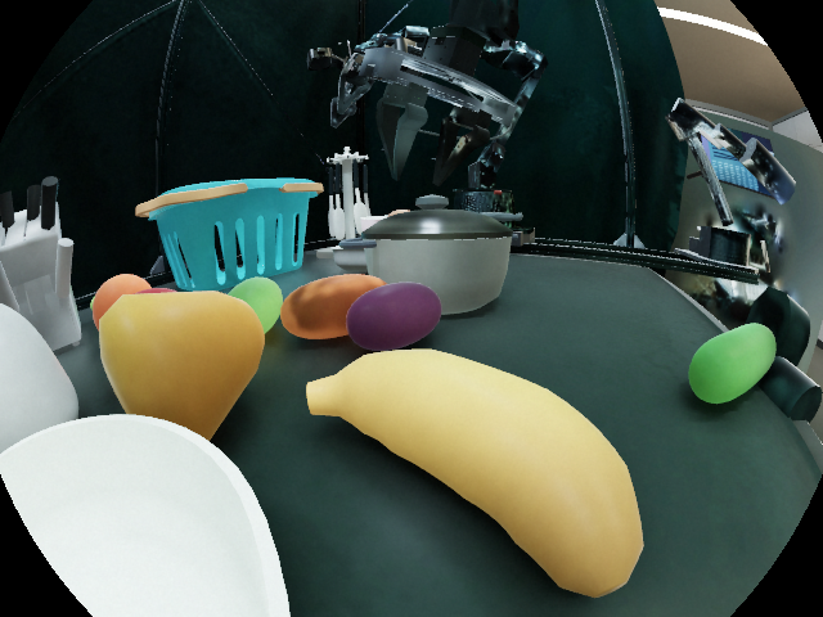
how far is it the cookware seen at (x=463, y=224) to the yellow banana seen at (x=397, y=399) About 142 millimetres, straight-line.
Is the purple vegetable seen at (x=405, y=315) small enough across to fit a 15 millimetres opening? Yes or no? No.
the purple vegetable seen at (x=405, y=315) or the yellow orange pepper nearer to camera I'd say the yellow orange pepper.
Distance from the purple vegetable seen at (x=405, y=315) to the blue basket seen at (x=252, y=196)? About 303 millimetres, straight-line.
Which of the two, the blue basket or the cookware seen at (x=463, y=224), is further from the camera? The blue basket sits farther back.
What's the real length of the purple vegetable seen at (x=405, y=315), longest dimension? It measures roughly 51 millimetres.
